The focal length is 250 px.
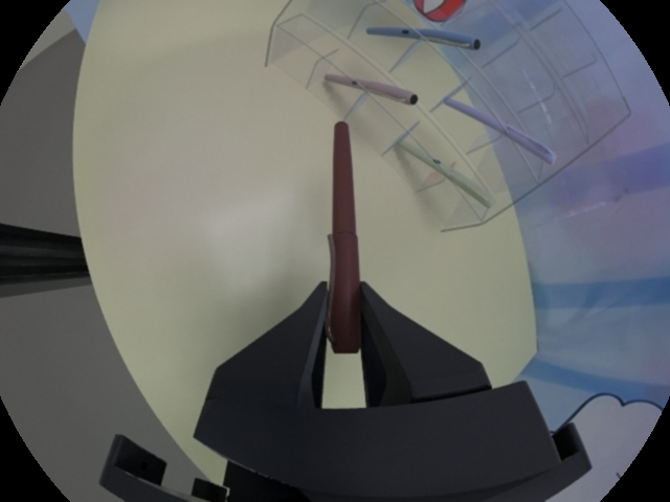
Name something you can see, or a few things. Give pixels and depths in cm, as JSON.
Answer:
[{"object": "lavender fountain pen", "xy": [527, 141], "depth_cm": 16.8}, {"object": "pale grey-green fountain pen", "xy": [490, 203], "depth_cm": 20.2}, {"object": "blue fountain pen", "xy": [474, 43], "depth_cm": 12.7}, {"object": "pinkish purple fountain pen", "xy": [410, 99], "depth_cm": 17.7}, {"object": "dark red fountain pen", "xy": [341, 305], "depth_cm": 10.5}]

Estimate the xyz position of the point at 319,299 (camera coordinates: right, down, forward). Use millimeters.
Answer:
(-6, 18, 90)

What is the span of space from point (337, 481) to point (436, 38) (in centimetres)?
26.8

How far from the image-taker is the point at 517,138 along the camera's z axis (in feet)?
0.576

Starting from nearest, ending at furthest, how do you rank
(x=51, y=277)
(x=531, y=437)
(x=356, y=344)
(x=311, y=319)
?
(x=531, y=437) → (x=311, y=319) → (x=356, y=344) → (x=51, y=277)

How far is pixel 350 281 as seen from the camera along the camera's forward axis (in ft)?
0.358

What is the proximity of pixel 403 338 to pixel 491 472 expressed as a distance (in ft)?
0.131

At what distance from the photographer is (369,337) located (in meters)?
0.102

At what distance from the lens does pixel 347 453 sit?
0.033 m

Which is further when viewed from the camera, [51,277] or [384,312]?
[51,277]

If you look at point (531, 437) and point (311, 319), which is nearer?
point (531, 437)

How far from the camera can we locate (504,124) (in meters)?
0.184

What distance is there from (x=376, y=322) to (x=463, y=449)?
4.6cm

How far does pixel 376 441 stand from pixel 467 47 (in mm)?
242

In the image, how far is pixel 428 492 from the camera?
25 mm

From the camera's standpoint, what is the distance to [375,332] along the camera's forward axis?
0.247 ft

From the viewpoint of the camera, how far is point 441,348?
5.4 cm

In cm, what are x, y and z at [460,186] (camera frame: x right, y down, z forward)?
(12.6, -6.5, 22.6)
